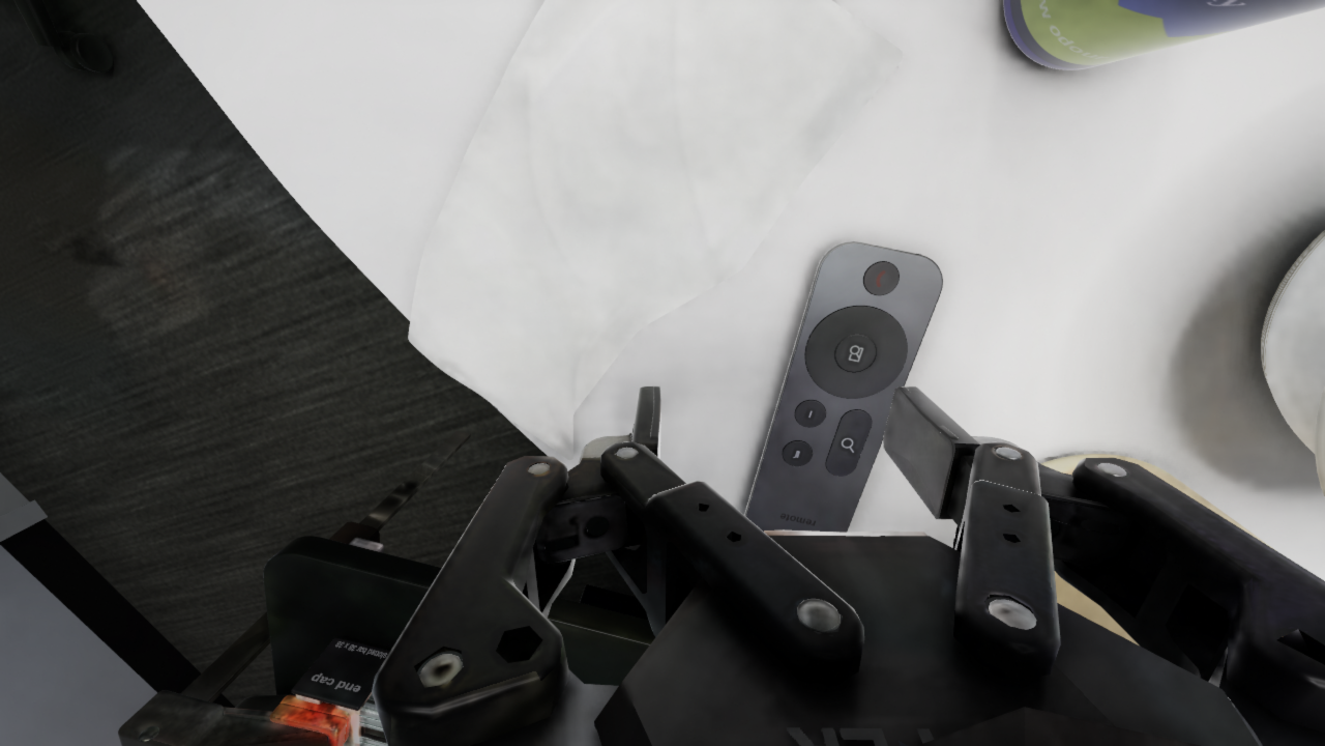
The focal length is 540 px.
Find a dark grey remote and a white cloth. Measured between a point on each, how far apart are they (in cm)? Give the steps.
Dark grey remote: at (849, 377), depth ≈ 21.7 cm
White cloth: at (636, 217), depth ≈ 21.1 cm
Gap across the image ≈ 10.7 cm
Depth gap = 21.7 - 21.1 = 0.6 cm
Total distance = √(gap across the image² + depth gap²) = √(10.7² + 0.6²) = 10.7 cm
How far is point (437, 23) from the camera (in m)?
0.196
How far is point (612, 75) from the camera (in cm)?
19.3
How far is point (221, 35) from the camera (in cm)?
20.7
